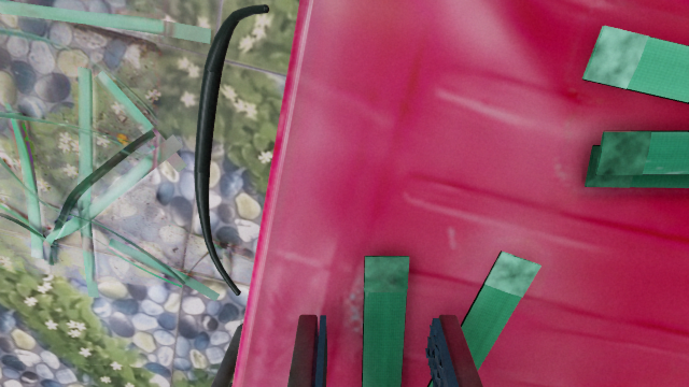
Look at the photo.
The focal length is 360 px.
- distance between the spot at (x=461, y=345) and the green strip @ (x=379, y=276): 3.4 cm
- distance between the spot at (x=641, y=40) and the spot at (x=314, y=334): 13.3 cm
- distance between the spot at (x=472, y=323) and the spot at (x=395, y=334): 3.0 cm
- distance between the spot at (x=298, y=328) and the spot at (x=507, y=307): 7.8 cm
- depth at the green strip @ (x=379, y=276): 12.8 cm
